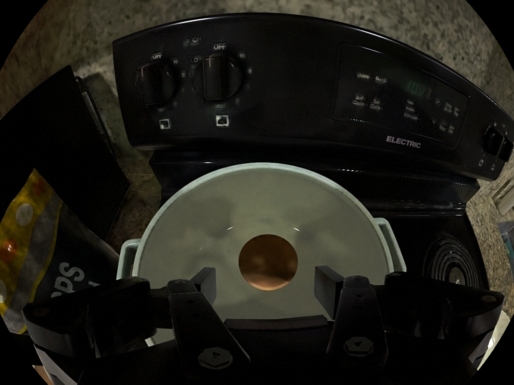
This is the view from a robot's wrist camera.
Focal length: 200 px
Q: Specify the displacement of the fingertips to the surface at 43,136, resolved along the gripper's left-right, up-down and forward-back axes. (Unit: cm) Say it as you would aloud.
A: left: thirty-three centimetres, up: fifteen centimetres, forward: two centimetres
Q: Tell me how to nudge the arm so it's aiming right at the range knob located at 208,75. (Unit: cm) Say it as you would aloud.
A: left: five centimetres, up: seventeen centimetres
Q: To line the hand up with the surface at 292,96, how far left or right, and how far up or down (cm)? Say it as you would aloud.
A: right: three centimetres, up: seventeen centimetres
Q: how far ahead of the gripper tips is the surface at 266,274 along its axis
(Unit: cm) Say it as you would aloud.
A: one centimetre
Q: What's the distance from my viewpoint to the range knob located at 208,75 (cm)? Say it as you would aloud.
A: fifteen centimetres
Q: What's the approach-axis offset to the surface at 292,96 from the fingertips (cm)? Say it as you would aloud.
A: four centimetres
